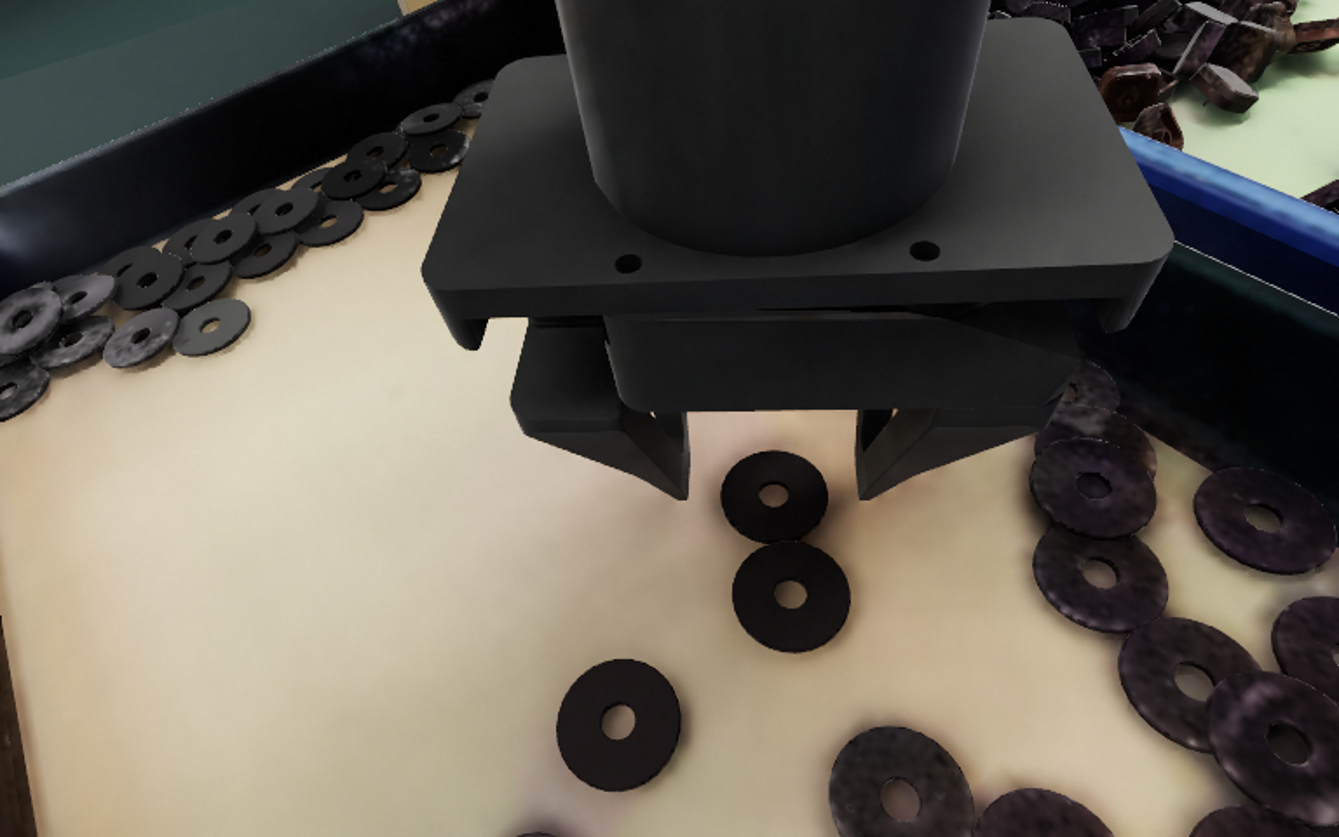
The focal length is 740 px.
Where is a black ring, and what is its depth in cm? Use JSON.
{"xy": [778, 529], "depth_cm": 19.5}
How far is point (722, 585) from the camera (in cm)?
19.1
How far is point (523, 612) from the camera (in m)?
0.193
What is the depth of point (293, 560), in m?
0.213
